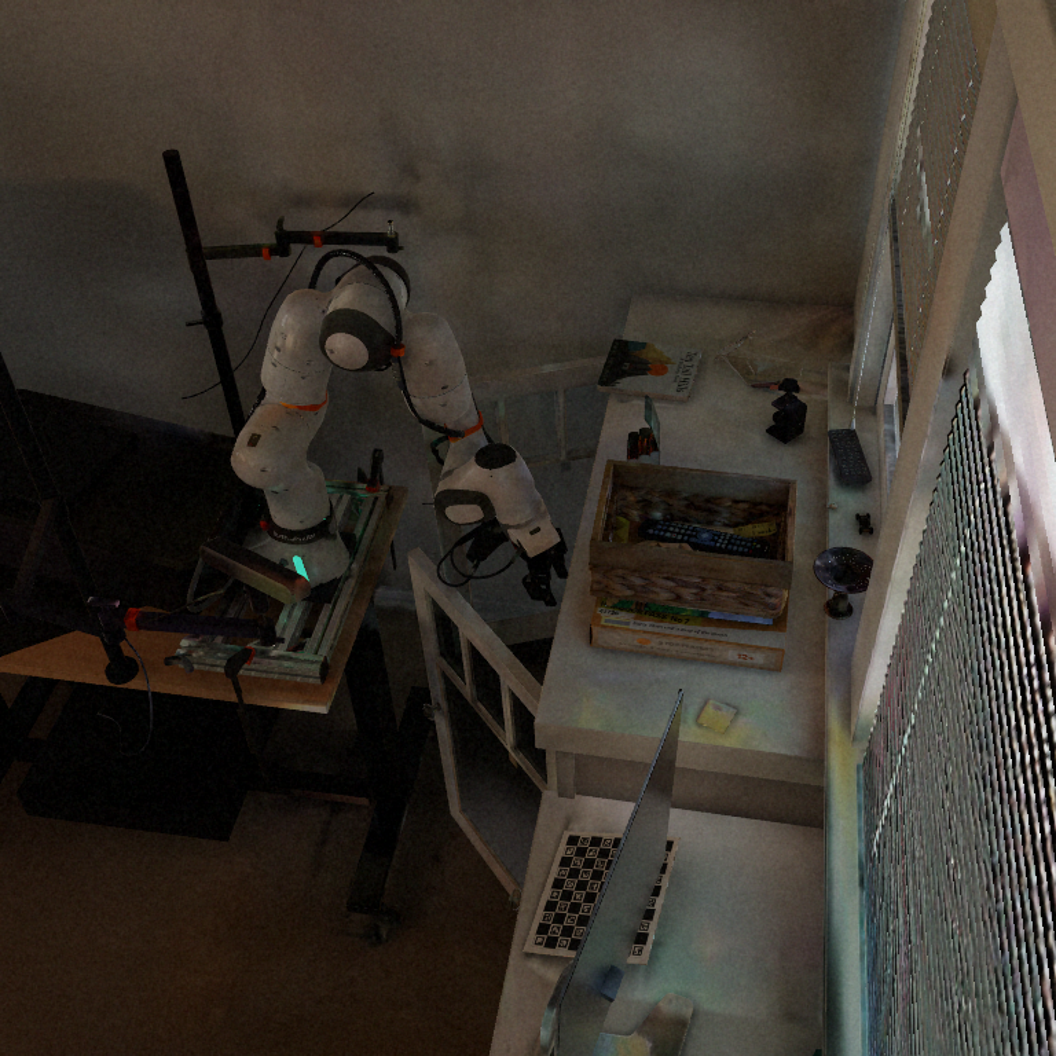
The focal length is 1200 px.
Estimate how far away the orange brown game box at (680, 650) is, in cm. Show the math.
Actual span ~ 29.5 cm
Edge pixels: (590, 638), (782, 664)
Span in pixels = sqrt((782 - 590)**2 + (664 - 638)**2) = 194 px
Distance = focal length * actual span / span in pixels = 1200 * 29.5 / 194 = 182.5 cm
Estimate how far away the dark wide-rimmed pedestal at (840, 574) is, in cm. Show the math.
Actual span ~ 11.0 cm
Edge pixels: (831, 617), (847, 547)
Span in pixels = sqrt((847 - 831)**2 + (617 - 547)**2) = 72 px
Distance = focal length * actual span / span in pixels = 1200 * 11.0 / 72 = 183.3 cm
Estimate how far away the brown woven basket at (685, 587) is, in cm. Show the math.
Actual span ~ 30.0 cm
Edge pixels: (592, 528), (794, 550)
Span in pixels = sqrt((794 - 592)**2 + (550 - 528)**2) = 203 px
Distance = focal length * actual span / span in pixels = 1200 * 30.0 / 203 = 177.3 cm
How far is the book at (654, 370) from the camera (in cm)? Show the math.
Actual span ~ 18.4 cm
Edge pixels: (603, 364), (695, 376)
Span in pixels = sqrt((695 - 603)**2 + (376 - 364)**2) = 93 px
Distance = focal length * actual span / span in pixels = 1200 * 18.4 / 93 = 237.4 cm
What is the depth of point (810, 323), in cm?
248.3
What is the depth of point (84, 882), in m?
2.840
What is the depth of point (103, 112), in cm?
253.3
